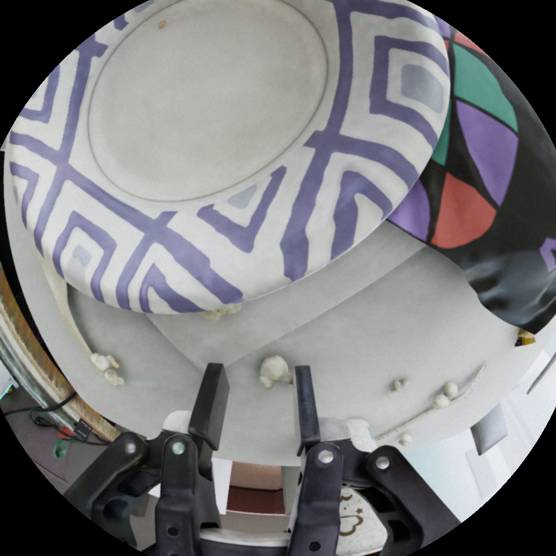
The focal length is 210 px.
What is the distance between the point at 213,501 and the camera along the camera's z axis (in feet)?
0.140

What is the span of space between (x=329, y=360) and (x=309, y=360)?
11mm

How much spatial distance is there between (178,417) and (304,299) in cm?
7.2

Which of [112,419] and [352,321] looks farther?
[112,419]

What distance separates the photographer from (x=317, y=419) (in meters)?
0.063

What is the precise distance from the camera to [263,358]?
10.5 centimetres

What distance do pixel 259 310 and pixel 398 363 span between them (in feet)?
0.310

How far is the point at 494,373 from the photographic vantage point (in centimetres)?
13.7

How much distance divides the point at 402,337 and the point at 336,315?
45 millimetres

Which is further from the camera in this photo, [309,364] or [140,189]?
[309,364]

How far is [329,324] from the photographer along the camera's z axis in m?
0.095

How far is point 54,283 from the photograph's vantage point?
8.1 cm

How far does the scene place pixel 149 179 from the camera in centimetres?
6.4

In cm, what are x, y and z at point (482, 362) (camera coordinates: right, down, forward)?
(19.5, 8.0, 12.1)

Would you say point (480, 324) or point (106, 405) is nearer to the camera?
point (480, 324)

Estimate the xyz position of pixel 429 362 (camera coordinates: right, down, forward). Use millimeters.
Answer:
(105, 59, 112)

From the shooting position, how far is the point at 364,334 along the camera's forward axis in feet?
0.321

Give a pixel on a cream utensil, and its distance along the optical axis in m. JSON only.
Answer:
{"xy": [464, 396], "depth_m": 0.120}
